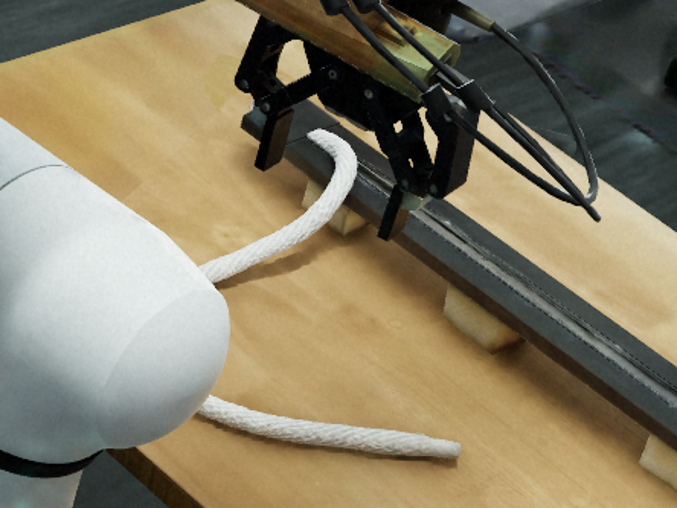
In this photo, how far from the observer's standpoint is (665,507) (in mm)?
1827

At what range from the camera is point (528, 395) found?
190.0 cm

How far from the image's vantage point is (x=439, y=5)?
138.6 cm

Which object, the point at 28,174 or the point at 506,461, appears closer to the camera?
the point at 28,174

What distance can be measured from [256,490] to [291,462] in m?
0.044

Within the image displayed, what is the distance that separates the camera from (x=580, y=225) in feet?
6.921

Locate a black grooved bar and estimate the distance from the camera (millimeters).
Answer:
[506,305], 1893 millimeters

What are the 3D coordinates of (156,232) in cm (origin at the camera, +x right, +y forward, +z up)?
(-9.1, 122.5, 1.1)

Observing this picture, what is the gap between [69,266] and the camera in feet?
3.911

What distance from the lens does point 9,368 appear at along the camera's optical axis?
1207mm

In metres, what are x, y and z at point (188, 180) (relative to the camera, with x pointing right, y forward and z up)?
(-0.124, 2.035, 0.060)

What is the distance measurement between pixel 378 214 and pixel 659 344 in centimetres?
25.4

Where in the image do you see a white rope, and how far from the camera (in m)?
[415, 440], 1.802 m

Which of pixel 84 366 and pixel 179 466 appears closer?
pixel 84 366

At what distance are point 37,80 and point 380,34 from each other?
0.840 m

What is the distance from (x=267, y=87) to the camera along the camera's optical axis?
1474 mm

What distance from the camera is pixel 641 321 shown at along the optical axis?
2.014 metres

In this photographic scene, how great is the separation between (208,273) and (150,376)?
723 mm

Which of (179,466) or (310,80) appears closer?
(310,80)
